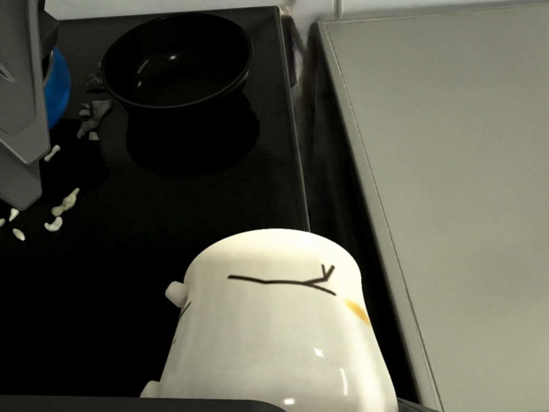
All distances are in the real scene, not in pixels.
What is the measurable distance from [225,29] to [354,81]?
0.544ft

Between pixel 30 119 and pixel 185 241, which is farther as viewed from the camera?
pixel 185 241

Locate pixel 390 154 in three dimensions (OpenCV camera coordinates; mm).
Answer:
(121, -54, 499)

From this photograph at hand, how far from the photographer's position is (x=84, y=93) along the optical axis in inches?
22.48

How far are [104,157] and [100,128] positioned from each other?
0.049m

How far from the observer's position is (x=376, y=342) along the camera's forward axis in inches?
5.67

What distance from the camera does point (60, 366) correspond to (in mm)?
354

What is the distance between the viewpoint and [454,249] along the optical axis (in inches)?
16.53

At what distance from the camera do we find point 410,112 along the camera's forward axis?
54.1 centimetres

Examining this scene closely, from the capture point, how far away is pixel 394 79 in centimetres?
58.2

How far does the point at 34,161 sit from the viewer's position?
0.182m

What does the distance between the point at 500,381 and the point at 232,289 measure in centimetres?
28.9

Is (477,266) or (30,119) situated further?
(477,266)

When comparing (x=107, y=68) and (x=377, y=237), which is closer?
(x=377, y=237)

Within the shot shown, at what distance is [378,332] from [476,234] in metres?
0.129

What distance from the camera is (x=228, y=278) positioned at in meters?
0.144

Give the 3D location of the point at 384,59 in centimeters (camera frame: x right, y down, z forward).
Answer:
(14.1, -18.7, 60.9)
